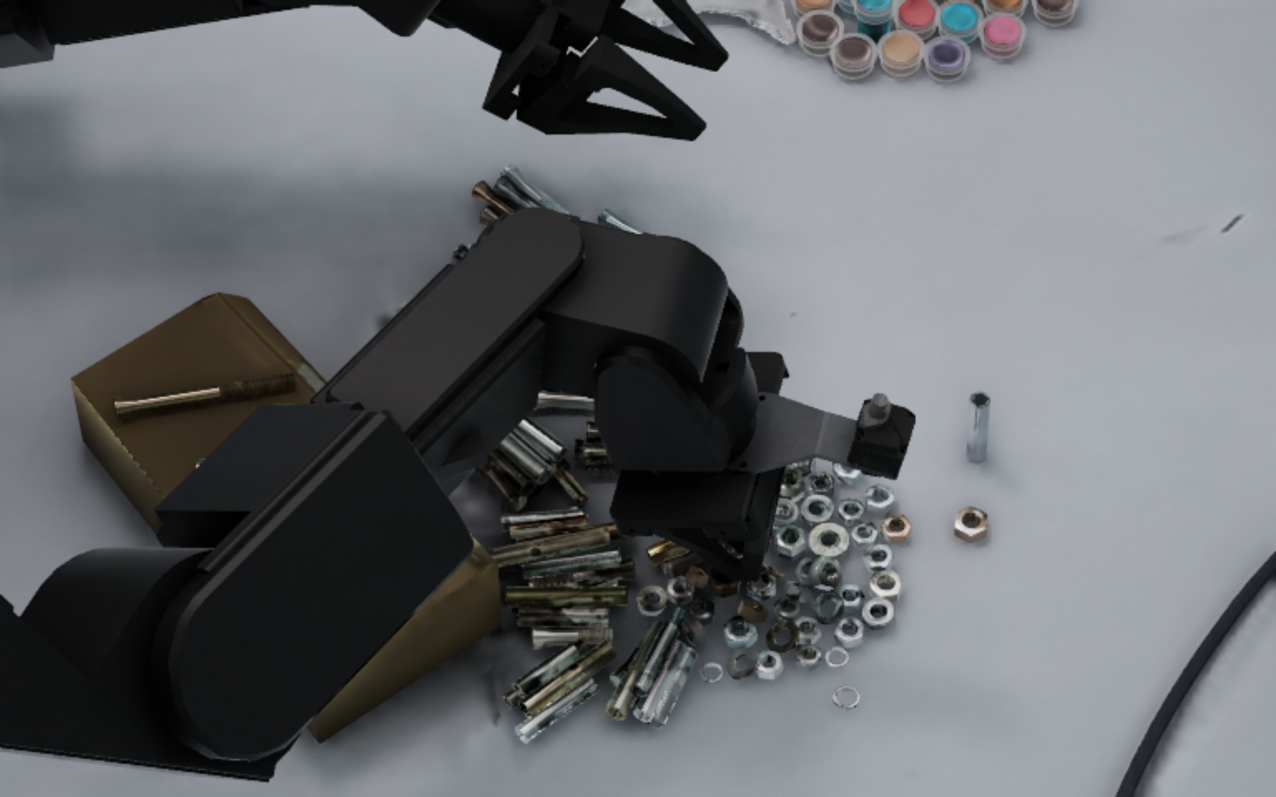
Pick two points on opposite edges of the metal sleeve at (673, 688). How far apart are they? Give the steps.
Physical span: about 4.4 cm
Edge pixels: (654, 727), (693, 649)
Apparent span = sqrt((693 - 654)^2 + (727 - 649)^2) = 87 px
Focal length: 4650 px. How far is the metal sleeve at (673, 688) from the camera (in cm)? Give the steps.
Depth = focal length * physical span / apparent span = 4650 * 4.4 / 87 = 235.2 cm
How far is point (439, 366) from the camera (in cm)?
205.1
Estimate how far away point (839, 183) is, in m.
2.417
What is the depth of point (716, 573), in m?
2.263
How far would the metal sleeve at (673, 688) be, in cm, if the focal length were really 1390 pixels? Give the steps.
Depth = focal length * physical span / apparent span = 1390 * 4.4 / 87 = 70.3 cm
